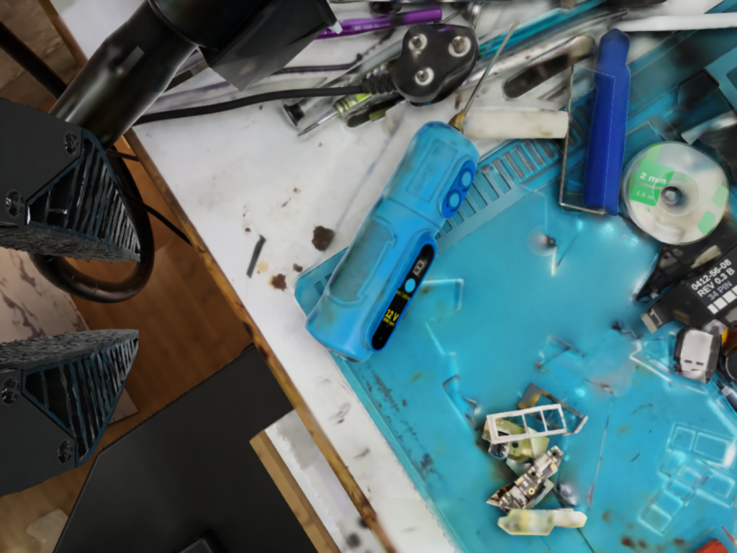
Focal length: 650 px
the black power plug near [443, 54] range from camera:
12.8 inches.
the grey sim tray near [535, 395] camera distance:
13.2 inches.
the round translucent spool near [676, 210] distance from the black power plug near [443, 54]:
5.5 inches.
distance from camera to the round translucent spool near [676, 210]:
12.7 inches.
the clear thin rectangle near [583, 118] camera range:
12.9 inches.
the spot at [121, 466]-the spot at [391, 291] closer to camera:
The spot at [391, 291].
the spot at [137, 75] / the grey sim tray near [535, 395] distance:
9.4 inches.
